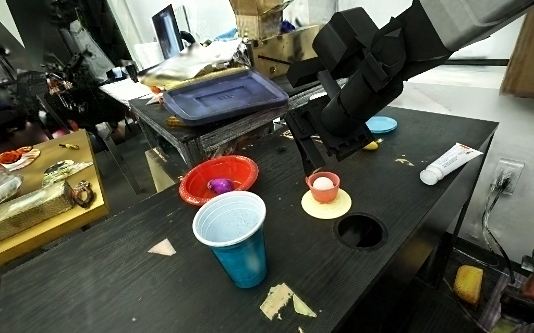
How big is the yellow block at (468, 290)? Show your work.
Real size ≈ 16.6 cm
Opposite edges: (465, 307), (474, 266)
Size in the image = √((474 - 465)² + (307 - 266)²) = 42 px
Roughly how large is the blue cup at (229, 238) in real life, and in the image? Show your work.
Real size ≈ 12.3 cm
Opposite edges: (228, 192), (230, 278)
Size in the image = √((230 - 228)² + (278 - 192)²) = 86 px
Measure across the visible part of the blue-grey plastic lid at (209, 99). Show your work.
Real size ≈ 37.8 cm
Opposite edges: (166, 110), (277, 84)
Size in the image = √((277 - 166)² + (110 - 84)²) = 114 px
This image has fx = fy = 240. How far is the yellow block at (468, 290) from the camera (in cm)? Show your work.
Distance from the camera = focal length · real size / size in the image = 240 · 16.6 / 42 = 94.9 cm
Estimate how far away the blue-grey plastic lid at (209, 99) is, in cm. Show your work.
Distance from the camera = focal length · real size / size in the image = 240 · 37.8 / 114 = 79.6 cm
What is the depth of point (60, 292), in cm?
41.6
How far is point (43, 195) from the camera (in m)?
0.570
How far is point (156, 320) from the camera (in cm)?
34.7
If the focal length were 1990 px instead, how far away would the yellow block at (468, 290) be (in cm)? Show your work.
Distance from the camera = focal length · real size / size in the image = 1990 · 16.6 / 42 = 786.5 cm
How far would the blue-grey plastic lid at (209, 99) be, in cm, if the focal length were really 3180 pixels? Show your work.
Distance from the camera = focal length · real size / size in the image = 3180 · 37.8 / 114 = 1054.4 cm
